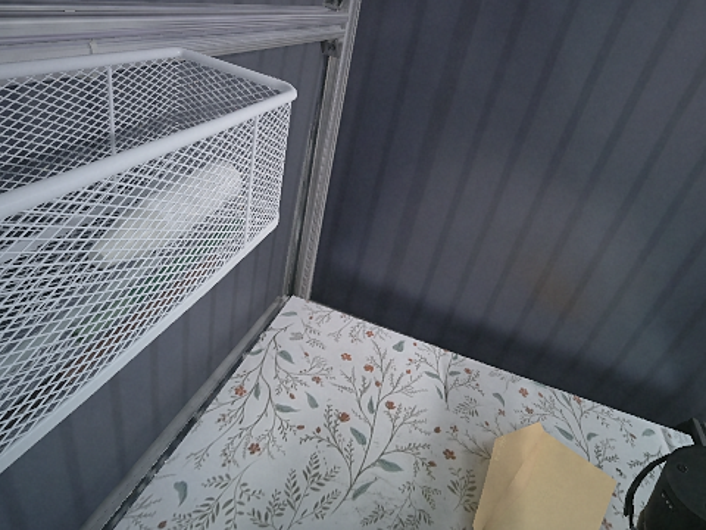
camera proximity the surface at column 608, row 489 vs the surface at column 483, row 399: The surface at column 608, row 489
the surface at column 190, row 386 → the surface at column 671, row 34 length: 74 cm
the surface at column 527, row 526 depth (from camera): 56 cm
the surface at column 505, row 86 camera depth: 63 cm
